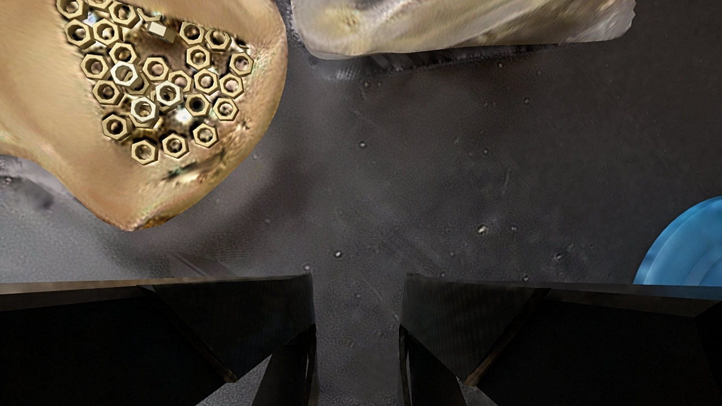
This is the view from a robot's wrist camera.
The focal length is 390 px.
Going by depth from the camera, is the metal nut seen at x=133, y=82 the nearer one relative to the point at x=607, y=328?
Nope.

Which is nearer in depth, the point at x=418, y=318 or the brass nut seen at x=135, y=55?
The point at x=418, y=318.

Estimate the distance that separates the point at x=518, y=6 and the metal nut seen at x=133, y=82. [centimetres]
Roughly 13.1 centimetres.

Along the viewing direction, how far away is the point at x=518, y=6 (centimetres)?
Roughly 13.0 centimetres.

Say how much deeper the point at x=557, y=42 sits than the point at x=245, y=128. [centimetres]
Roughly 2.4 centimetres.

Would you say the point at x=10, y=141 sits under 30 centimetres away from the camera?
Yep.

